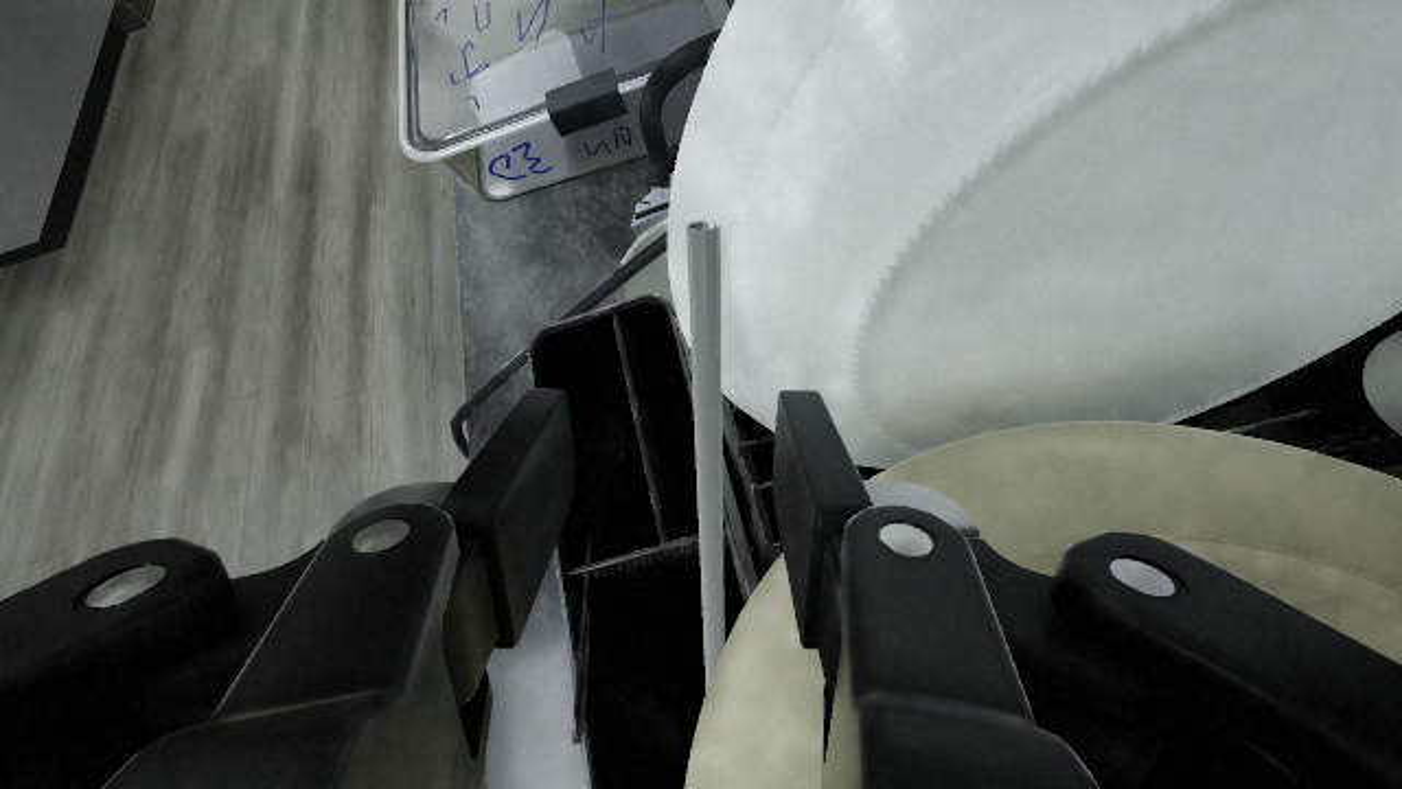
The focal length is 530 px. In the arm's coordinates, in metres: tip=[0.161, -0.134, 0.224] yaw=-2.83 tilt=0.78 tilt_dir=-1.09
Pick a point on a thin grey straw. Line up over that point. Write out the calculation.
Thin grey straw: pixel (699, 257)
Spot straight below the gripper: (753, 539)
Gap right in the picture ≈ 0.004 m
Gap up in the picture ≈ 0.044 m
Picture right, in the arm's axes = (cos(yaw), sin(yaw)) = (cos(-2.83), sin(-2.83)) = (-0.952, -0.307)
Picture up, in the arm's axes = (-sin(yaw), cos(yaw)) = (0.307, -0.952)
Move = gap right · picture right + gap up · picture up = 0.004 · (-0.952, -0.307) + 0.044 · (0.307, -0.952) = (0.010, -0.043) m
Target = tip + move = (0.161, -0.134) + (0.010, -0.043) = (0.171, -0.177) m
Length of the move = √(0.010² + (-0.043)²) = 0.044 m
Lined up before the move (within 0.02 m)? 0.044 ≥ 0.02, so no
